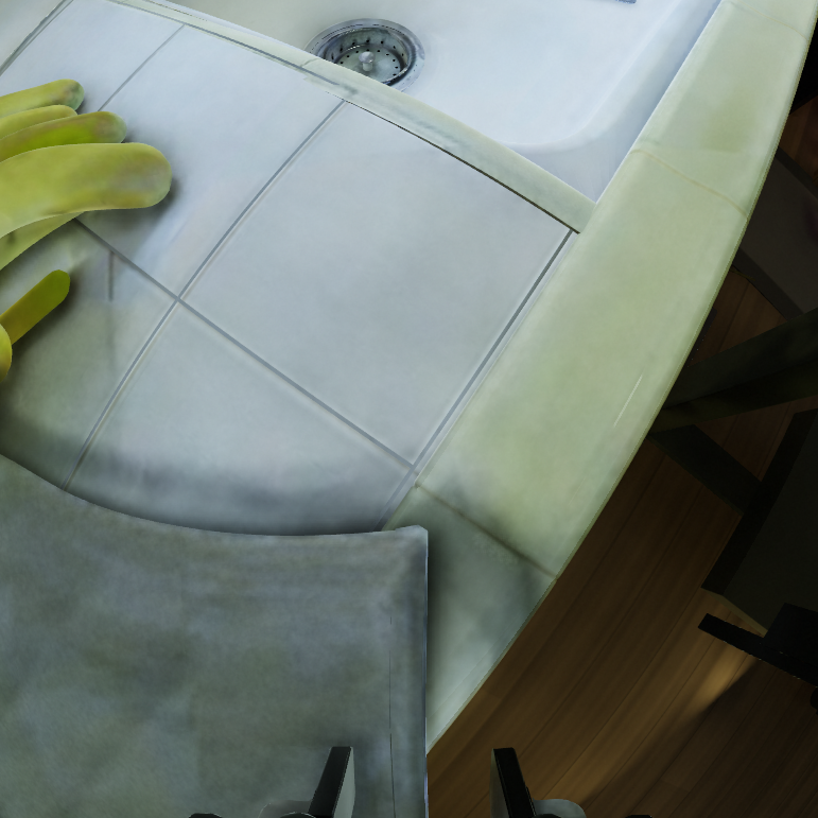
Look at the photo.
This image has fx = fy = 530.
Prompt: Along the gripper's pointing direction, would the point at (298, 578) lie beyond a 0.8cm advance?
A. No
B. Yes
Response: B

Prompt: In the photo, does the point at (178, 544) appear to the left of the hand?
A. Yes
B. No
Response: A

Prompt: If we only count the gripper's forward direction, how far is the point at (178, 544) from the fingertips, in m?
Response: 0.023m.

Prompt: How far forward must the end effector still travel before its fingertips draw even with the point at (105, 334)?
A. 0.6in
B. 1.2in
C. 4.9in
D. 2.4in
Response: B

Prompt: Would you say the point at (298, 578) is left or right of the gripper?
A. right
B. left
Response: B

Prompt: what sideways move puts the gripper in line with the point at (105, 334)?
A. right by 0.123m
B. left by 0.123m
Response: B

